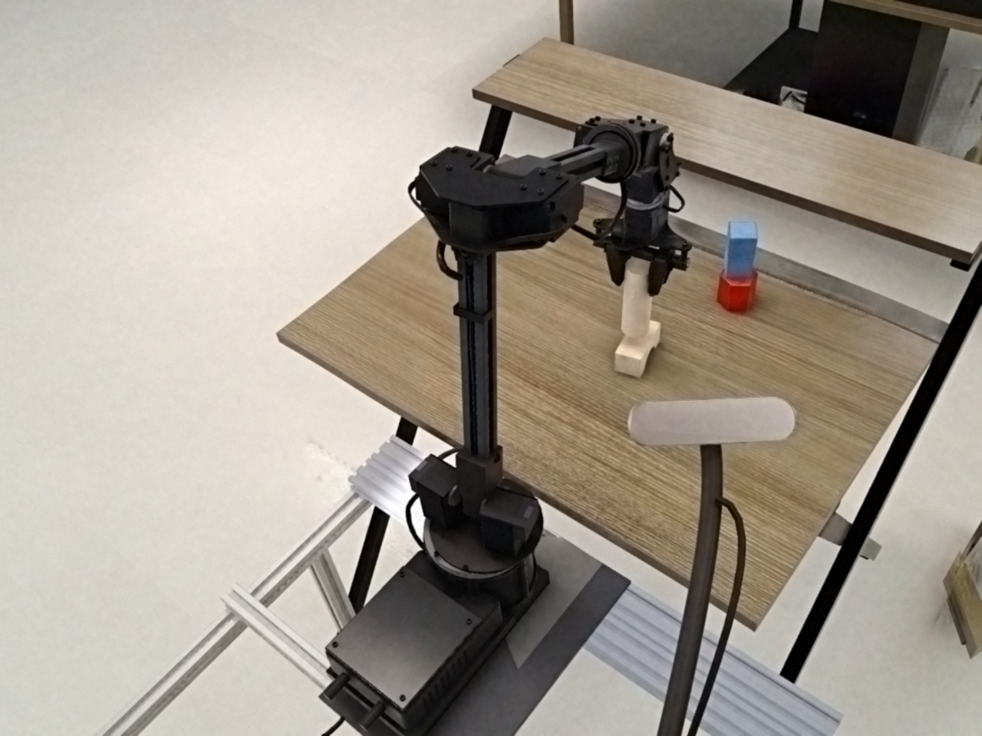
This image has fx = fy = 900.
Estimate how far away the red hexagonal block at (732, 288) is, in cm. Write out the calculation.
Actual size ≈ 4.2 cm
Edge pixels: (718, 287), (754, 291)
Size in pixels = √((754 - 718)² + (291 - 287)²) = 36 px
Depth = focal length × actual size / size in pixels = 900 × 4.2 / 36 = 105.0 cm
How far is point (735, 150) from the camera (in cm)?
103.9
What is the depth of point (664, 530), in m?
0.86
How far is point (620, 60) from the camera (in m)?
1.20
